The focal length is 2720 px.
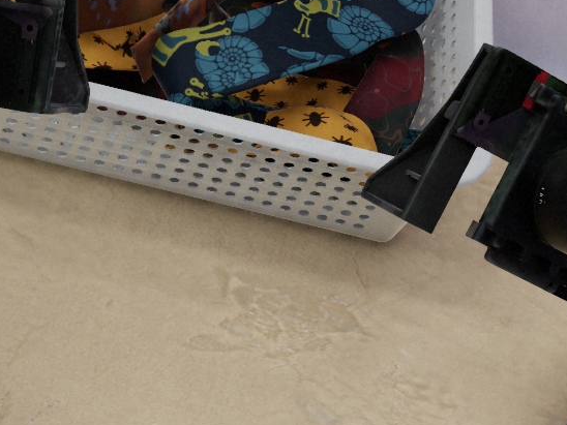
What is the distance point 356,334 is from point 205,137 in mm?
156

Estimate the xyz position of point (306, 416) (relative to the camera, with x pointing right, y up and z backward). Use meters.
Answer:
(0.014, -0.122, -1.629)

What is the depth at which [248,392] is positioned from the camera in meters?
1.628

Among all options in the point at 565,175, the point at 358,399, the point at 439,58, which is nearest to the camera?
the point at 565,175

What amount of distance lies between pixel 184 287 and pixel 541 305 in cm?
24.1

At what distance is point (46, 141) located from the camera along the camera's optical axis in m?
1.709

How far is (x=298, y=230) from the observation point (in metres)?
1.727

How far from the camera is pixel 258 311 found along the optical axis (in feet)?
5.486

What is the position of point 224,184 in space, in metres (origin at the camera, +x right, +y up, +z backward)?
(-0.037, 0.017, -1.699)

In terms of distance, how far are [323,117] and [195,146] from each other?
9.2 centimetres

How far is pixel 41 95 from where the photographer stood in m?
1.272

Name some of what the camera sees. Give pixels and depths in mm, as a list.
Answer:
- dark blue patterned tie (335,18): 1704 mm

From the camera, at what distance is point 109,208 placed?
1.691m

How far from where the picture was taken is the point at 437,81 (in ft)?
5.807

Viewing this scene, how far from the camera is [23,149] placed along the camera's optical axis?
168.7cm

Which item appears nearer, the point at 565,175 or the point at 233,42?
the point at 565,175

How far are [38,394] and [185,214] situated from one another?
0.598 feet

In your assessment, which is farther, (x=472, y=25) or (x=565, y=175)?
(x=472, y=25)
